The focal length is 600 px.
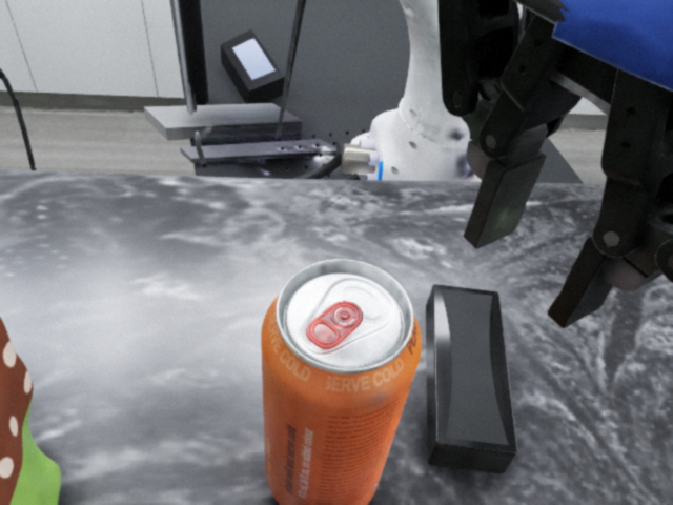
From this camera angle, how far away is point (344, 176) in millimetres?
796

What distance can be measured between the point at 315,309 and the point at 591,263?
105mm

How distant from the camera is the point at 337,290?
0.807 feet

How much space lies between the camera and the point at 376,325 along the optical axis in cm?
23.6

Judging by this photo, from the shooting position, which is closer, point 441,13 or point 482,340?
point 441,13

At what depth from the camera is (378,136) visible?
71.1 cm

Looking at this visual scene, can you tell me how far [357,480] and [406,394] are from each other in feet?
0.210

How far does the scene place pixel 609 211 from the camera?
0.539ft

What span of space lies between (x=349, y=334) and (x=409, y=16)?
0.392m

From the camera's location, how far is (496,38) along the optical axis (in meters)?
0.204

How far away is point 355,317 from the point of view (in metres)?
0.237

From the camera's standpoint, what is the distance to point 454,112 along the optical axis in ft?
0.667

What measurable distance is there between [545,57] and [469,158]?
0.056m

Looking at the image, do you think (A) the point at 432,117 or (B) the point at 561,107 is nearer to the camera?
(B) the point at 561,107

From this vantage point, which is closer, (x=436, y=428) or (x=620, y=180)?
(x=620, y=180)

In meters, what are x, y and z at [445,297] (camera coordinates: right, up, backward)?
(0.074, -0.030, -0.406)

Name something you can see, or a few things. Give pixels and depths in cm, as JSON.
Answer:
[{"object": "orange can", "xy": [335, 319], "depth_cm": 23.6}, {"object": "black rectangular block", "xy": [485, 406], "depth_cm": 35.3}]

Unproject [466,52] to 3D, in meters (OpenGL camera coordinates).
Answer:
(0.041, 0.064, -0.191)
